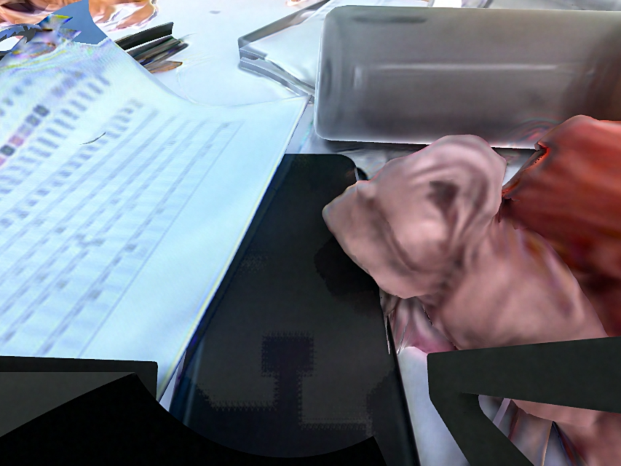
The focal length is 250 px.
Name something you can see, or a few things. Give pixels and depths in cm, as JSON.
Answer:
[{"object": "dusty pink twisted skein", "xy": [440, 191], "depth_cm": 9.5}]

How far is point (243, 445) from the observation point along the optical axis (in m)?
0.078

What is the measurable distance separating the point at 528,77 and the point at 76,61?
266mm

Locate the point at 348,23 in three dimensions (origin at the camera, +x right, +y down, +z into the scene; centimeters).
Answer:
(1.7, -10.4, 12.9)

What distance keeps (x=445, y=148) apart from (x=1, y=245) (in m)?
0.213

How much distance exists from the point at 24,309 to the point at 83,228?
0.145ft

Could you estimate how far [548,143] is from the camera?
0.356 feet

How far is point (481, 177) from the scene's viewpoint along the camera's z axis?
8.8cm

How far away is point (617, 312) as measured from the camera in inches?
2.80

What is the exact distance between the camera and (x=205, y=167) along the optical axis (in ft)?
0.496

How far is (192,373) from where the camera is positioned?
8.7cm

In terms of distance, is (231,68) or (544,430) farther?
(231,68)

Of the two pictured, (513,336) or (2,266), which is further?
(2,266)

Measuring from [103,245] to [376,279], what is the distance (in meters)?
0.134

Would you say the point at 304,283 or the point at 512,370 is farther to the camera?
the point at 304,283

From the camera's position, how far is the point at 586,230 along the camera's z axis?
83mm

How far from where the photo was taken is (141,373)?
7.0cm

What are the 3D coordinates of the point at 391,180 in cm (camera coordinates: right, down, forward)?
(2.7, -1.9, 9.3)
